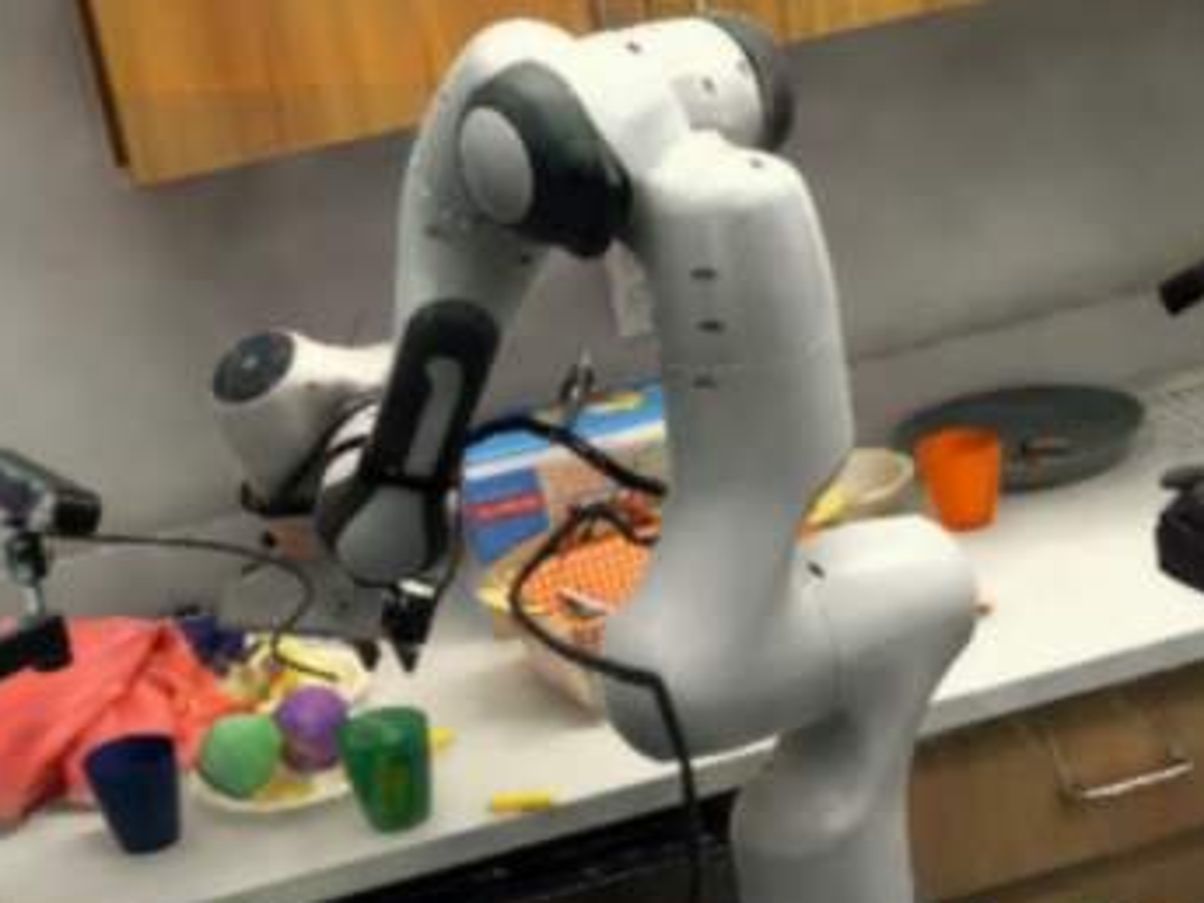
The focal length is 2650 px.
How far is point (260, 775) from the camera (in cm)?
219.0
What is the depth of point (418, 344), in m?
1.715
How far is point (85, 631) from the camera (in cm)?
241.5
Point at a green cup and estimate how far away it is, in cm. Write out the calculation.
Position in the image: (400, 768)
Opposite edges: (381, 707), (381, 832)
Apparent size = 832 - 707 = 125 px
Real size ≈ 10.5 cm
Distance from the camera = focal length * real size / apparent size = 2650 * 10.5 / 125 = 222.6 cm
